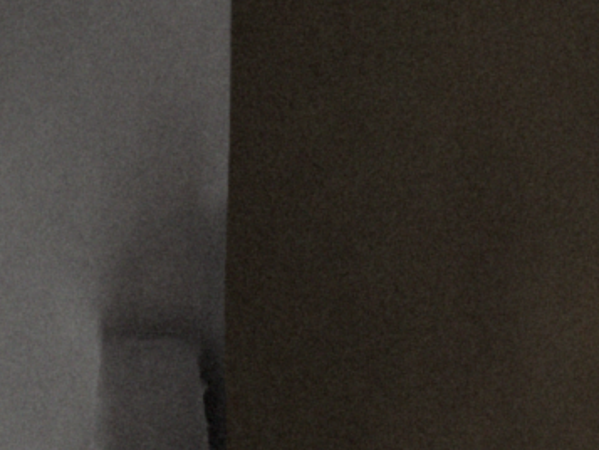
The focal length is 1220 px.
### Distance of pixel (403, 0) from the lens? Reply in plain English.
The distance between the lens and pixel (403, 0) is 25.1 cm.

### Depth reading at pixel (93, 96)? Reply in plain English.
The depth of pixel (93, 96) is 10.6 cm.

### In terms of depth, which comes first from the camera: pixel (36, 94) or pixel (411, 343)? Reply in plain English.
In the depth comparison of pixel (36, 94) and pixel (411, 343), the closer one is pixel (36, 94).

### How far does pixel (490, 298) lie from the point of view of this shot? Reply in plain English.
The estimated depth of pixel (490, 298) from the camera is 26.2 cm.

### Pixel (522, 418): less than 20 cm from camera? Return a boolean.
false

